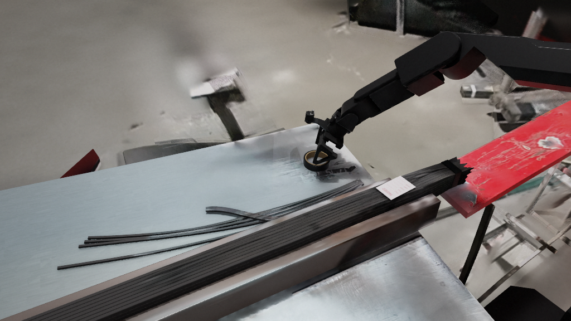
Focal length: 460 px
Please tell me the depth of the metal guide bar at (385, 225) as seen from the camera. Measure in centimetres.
Maybe 113.7 cm.
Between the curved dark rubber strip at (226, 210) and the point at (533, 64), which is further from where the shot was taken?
The more distant is the curved dark rubber strip at (226, 210).
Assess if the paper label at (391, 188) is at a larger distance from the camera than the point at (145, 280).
yes
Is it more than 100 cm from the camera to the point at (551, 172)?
yes
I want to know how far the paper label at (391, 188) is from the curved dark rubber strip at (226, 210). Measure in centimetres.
About 44.6 cm.
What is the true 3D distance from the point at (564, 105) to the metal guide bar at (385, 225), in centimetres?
That's roughly 110.7 cm.
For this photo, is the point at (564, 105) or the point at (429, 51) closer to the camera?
The point at (429, 51) is closest.
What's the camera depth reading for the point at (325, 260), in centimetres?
It's about 109.3 cm away.
